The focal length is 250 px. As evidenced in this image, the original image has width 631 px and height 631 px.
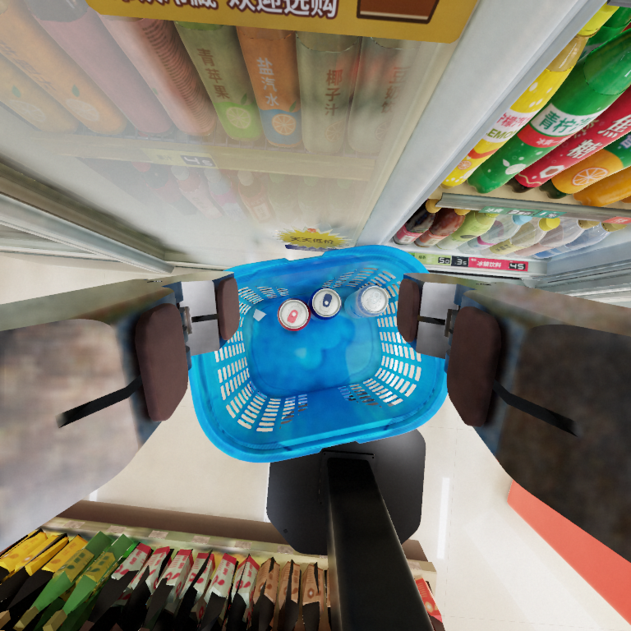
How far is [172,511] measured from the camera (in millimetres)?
1090

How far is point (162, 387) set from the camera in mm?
64

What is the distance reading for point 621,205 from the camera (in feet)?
1.493

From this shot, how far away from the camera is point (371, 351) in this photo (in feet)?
2.150

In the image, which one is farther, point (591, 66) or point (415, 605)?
point (415, 605)

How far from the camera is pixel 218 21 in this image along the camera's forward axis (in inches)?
4.66

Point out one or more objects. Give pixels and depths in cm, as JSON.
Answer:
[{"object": "red can", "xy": [299, 317], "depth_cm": 48.3}, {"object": "blue shopping basket", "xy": [320, 365], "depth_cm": 64.5}, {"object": "dark blue can", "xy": [331, 305], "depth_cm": 48.8}, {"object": "silver can", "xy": [375, 297], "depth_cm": 49.9}]

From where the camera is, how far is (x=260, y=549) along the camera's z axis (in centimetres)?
94.0

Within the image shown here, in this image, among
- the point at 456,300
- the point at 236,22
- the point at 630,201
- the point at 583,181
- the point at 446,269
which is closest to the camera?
the point at 456,300

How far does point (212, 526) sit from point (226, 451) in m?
0.975

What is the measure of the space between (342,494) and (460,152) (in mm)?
755

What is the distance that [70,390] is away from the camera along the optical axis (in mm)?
46

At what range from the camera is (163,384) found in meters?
0.065

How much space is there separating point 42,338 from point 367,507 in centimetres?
76.3

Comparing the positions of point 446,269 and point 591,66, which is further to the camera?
point 446,269

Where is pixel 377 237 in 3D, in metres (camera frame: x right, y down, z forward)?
(0.096, -0.120, 0.391)

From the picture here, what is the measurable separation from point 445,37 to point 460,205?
39.5cm

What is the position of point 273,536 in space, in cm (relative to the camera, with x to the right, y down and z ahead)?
(-17.2, 89.8, 102.8)
